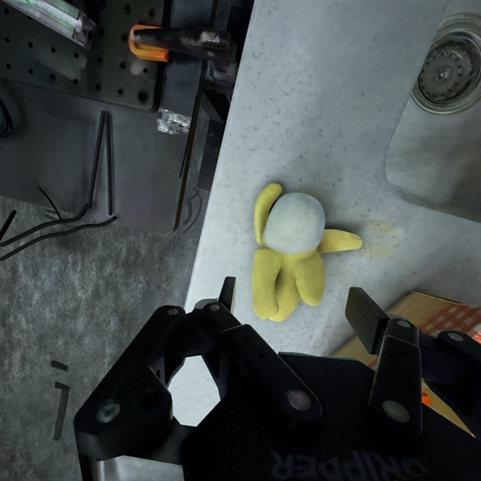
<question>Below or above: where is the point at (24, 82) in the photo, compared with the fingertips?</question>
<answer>In the photo, the point at (24, 82) is above the fingertips.</answer>
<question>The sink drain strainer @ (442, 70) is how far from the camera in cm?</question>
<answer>Somewhere near 34.1 cm.</answer>
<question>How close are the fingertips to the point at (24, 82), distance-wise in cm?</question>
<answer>Approximately 35.9 cm.</answer>
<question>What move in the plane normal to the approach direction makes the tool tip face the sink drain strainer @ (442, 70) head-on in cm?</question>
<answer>23.6 cm right and 21.1 cm up should do it.</answer>
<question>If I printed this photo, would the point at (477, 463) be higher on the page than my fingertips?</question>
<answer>No.</answer>
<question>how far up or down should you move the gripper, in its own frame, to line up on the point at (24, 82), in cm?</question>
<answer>The TCP, moving up or down in the tool frame to center on the point at (24, 82), needs to go 17.1 cm up.</answer>
